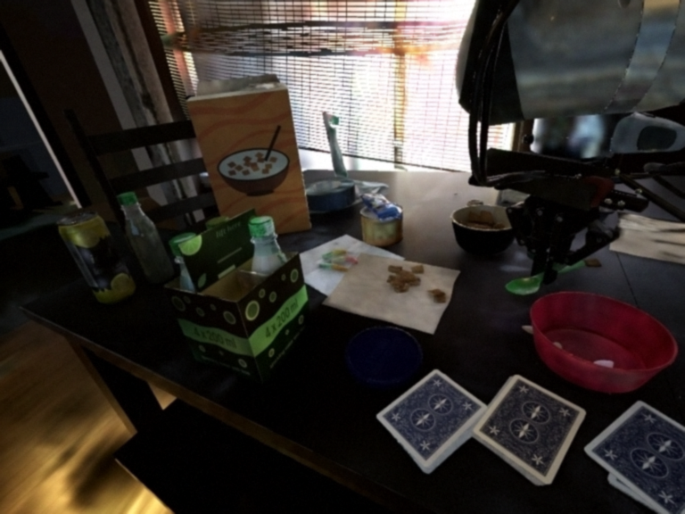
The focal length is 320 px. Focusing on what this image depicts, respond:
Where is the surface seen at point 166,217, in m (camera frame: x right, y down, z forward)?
(-0.646, -0.146, 1.181)

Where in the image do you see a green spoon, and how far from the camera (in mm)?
(529, 284), 450 mm

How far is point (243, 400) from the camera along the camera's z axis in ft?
1.149

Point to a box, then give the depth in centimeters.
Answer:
(274, 185), 68.9 centimeters

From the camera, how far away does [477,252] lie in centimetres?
54.0

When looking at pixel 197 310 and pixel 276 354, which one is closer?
pixel 197 310

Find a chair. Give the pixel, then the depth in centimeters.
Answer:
(164, 131), 114.0 centimeters

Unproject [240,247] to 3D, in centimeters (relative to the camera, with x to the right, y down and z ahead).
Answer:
(-11.9, -1.1, 37.6)

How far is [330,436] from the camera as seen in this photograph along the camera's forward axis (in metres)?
0.303

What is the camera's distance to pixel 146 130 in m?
1.106

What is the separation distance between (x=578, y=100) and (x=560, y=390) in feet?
0.870

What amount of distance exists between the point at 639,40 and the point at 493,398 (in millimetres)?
305

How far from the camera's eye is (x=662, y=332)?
31.8 centimetres

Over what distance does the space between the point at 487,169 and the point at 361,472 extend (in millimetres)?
328

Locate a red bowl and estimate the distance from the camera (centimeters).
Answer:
(570, 319), 38.7 centimeters

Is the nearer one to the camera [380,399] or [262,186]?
[380,399]

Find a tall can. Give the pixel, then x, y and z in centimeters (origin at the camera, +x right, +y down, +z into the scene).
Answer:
(97, 266), at (-39.2, 1.5, 51.6)

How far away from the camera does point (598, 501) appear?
0.238m

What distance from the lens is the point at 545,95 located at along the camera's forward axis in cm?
24.8

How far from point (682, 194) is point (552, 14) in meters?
0.254

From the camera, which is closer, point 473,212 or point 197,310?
point 197,310

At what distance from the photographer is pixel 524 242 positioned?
1.470ft
